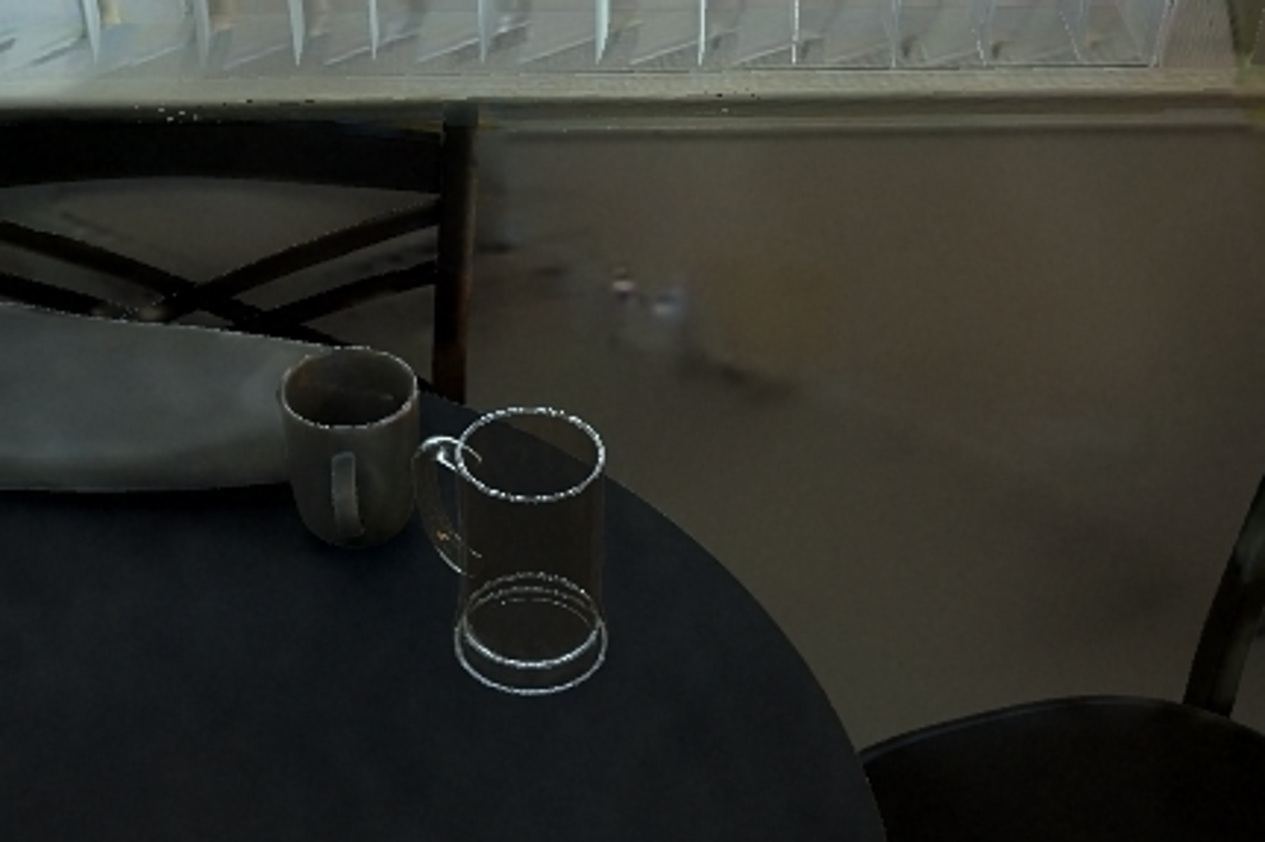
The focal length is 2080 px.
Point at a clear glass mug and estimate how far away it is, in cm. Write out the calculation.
Pixel: (509, 470)
Endpoints: (506, 410), (511, 691)
Apparent size = sqrt((511 - 506)**2 + (691 - 410)**2) = 281 px
True size ~ 17.2 cm
Distance = focal length * true size / apparent size = 2080 * 17.2 / 281 = 127.3 cm
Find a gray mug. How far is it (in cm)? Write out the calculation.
Pixel: (356, 459)
Endpoints: (340, 349), (368, 545)
Apparent size = sqrt((368 - 340)**2 + (545 - 349)**2) = 198 px
True size ~ 12.9 cm
Distance = focal length * true size / apparent size = 2080 * 12.9 / 198 = 135.5 cm
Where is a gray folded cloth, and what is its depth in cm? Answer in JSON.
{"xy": [151, 394], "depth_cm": 145.4}
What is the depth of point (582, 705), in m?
1.28
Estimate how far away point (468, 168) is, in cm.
153.9
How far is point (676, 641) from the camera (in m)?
1.33
